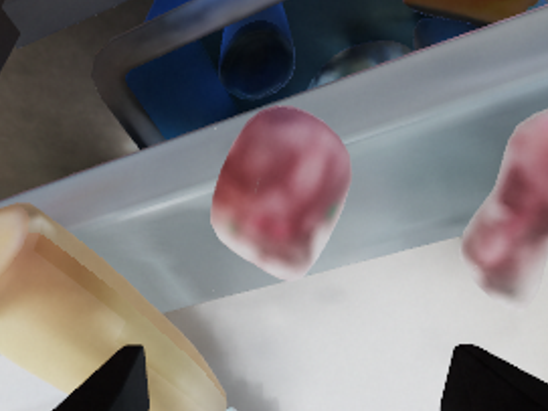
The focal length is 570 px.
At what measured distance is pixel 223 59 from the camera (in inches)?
20.58

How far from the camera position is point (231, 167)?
11.9cm

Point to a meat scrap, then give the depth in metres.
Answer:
(304, 171), 0.116 metres

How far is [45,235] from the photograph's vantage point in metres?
0.12

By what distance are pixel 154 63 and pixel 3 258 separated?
1.389 ft

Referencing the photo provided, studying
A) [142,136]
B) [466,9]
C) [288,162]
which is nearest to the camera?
[288,162]

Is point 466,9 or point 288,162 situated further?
point 466,9

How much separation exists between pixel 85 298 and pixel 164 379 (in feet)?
0.12

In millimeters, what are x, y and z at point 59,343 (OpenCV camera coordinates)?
(-48, 31, 121)

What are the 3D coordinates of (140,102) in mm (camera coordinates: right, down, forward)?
(-109, -83, 459)

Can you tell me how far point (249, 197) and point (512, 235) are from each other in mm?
61

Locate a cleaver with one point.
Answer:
(5, 272)

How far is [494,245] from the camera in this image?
0.14 m

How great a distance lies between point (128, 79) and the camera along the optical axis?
44.9 cm

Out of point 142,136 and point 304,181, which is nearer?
point 304,181

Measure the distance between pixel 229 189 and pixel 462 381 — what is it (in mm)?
60

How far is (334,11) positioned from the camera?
2.097ft

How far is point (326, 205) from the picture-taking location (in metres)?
0.12

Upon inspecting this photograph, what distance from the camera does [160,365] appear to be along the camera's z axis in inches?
5.69
